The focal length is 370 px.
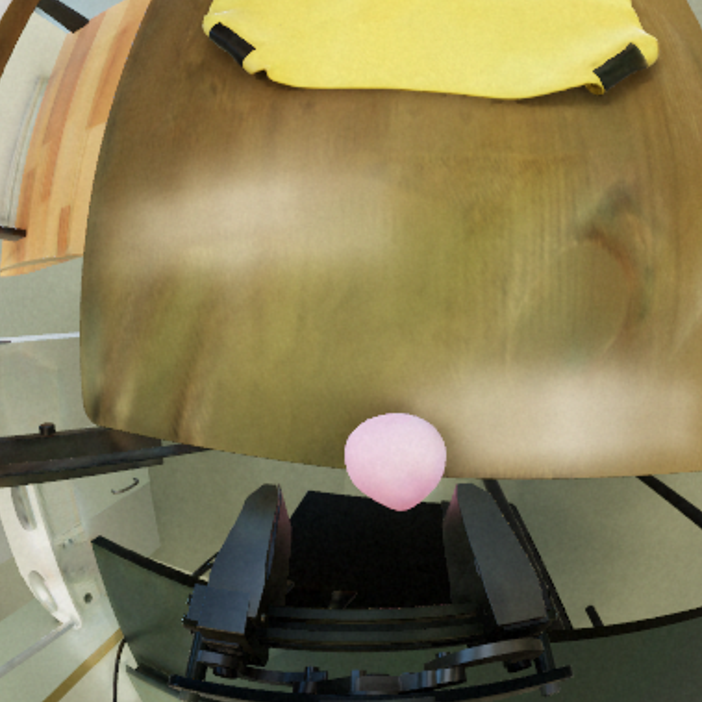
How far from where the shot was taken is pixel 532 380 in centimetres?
15.7

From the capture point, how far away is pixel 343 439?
17.5 centimetres

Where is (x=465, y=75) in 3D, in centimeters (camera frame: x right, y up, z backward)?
(5.8, 14.3, -14.7)

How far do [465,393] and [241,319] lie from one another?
4.49 inches

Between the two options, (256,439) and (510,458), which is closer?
(510,458)

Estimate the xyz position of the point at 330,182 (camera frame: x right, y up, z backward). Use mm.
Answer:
(-10, 82, -166)

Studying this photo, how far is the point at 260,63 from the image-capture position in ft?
0.501

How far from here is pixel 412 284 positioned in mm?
164

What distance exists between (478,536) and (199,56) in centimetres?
29.0

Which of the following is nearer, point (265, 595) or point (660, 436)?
point (265, 595)

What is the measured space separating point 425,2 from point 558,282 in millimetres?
181

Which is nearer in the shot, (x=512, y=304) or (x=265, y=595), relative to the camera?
(x=265, y=595)

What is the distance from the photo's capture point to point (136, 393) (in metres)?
0.195

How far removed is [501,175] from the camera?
6.00 inches

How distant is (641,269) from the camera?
0.142m

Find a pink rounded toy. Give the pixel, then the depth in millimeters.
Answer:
[410,445], 132 millimeters

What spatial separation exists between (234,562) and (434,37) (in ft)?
0.807

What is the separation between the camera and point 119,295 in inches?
7.58
